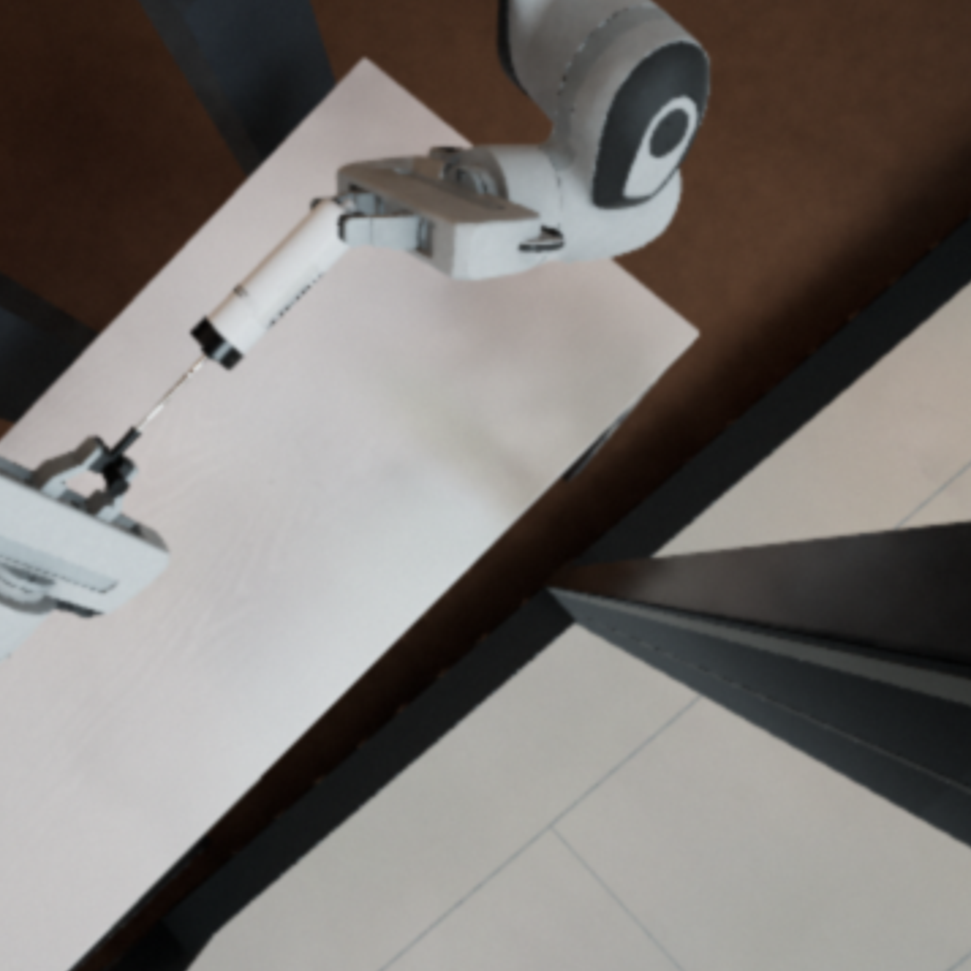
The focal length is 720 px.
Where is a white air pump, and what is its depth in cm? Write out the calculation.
Position in the image: (273, 284)
Opposite edges: (101, 474), (350, 200)
Span in pixels = sqrt((350 - 101)^2 + (474 - 200)^2) = 370 px
Physical span ≈ 25.9 cm
Depth = focal length * physical span / span in pixels = 720 * 25.9 / 370 = 50.4 cm
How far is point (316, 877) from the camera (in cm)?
149.2
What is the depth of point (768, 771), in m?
1.41
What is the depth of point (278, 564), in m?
0.75
